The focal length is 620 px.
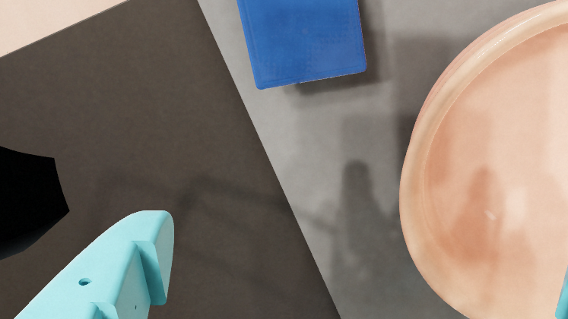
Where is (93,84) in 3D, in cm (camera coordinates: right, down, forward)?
(-6.1, -2.4, 19.9)

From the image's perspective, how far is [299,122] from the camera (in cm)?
20.1

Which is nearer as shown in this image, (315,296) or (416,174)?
(416,174)

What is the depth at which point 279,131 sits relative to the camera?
0.203 m

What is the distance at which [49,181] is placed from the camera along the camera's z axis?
0.017m

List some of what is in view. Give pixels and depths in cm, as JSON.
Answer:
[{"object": "blue cube", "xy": [319, 20], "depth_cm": 14.8}]

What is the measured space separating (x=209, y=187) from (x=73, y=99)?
0.053 metres

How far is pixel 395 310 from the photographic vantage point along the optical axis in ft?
0.774

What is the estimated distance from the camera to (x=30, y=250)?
22.8 centimetres

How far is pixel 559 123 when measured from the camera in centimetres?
19.2

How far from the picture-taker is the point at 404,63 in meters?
0.192

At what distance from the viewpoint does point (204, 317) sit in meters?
0.242

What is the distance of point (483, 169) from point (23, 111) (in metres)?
0.150

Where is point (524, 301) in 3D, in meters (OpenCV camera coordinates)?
(0.073, 0.043, 0.186)

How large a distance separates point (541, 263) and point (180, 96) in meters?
0.128

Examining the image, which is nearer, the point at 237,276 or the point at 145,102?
the point at 145,102

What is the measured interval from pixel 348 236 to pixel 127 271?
0.158 metres

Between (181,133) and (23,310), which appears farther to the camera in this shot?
(181,133)
